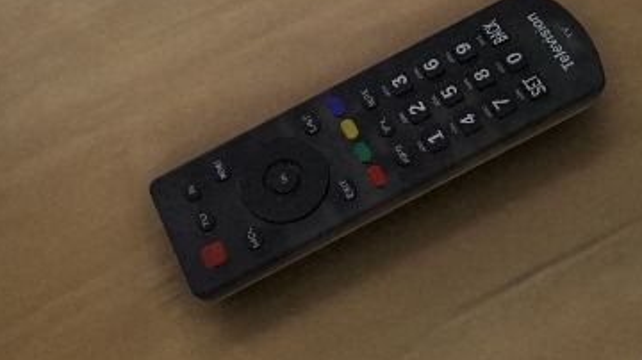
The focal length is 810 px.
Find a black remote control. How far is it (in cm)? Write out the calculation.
Position in the image: (230, 220)
Opposite edges: (173, 247), (586, 31)
Size in the image = √((586 − 173)² + (247 − 31)²) = 466 px
Real size ≈ 15.9 cm
Distance from the camera = focal length × real size / size in the image = 810 × 15.9 / 466 = 27.6 cm
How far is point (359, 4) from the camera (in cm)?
32.8
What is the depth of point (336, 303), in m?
0.280
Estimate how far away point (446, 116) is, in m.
0.275
